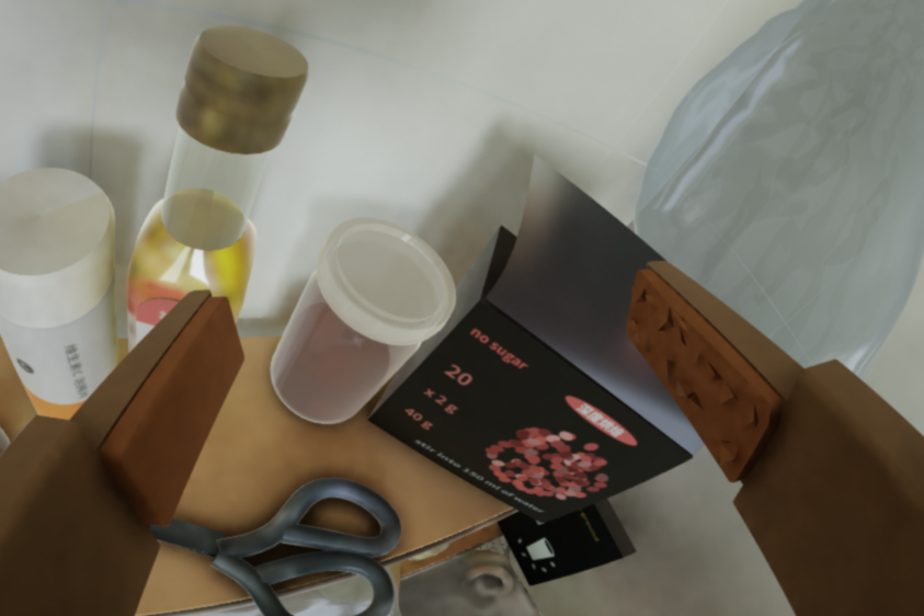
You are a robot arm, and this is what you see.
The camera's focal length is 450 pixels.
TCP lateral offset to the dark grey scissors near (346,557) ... left: 0.037 metres
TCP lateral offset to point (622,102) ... right: 0.133 metres
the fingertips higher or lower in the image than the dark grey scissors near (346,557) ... higher
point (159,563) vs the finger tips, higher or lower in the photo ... lower
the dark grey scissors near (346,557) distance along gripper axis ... 0.058 metres
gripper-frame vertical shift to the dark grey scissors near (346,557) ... down: 0.177 metres
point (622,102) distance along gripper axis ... 0.209 metres
